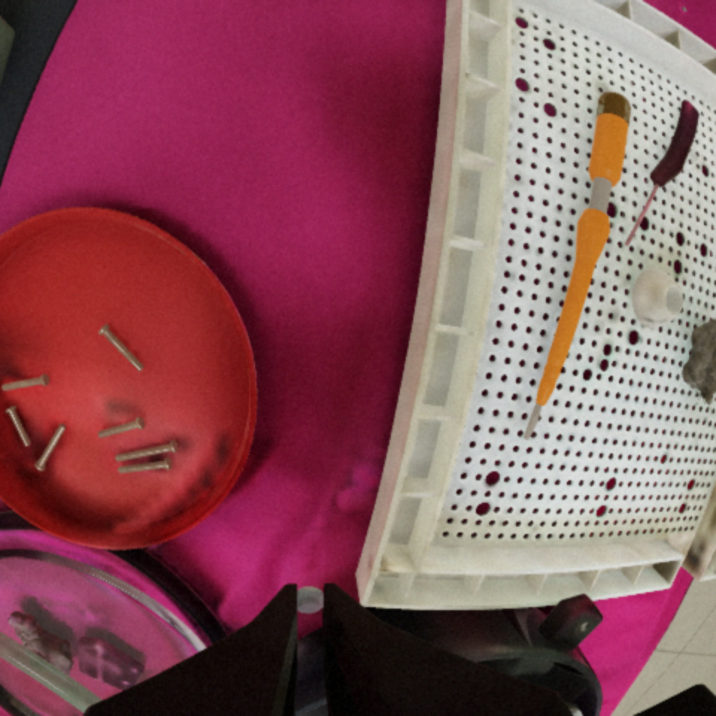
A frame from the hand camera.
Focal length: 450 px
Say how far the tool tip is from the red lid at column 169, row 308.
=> Distance is 9.0 cm.
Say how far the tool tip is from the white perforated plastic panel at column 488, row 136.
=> Distance is 14.1 cm.
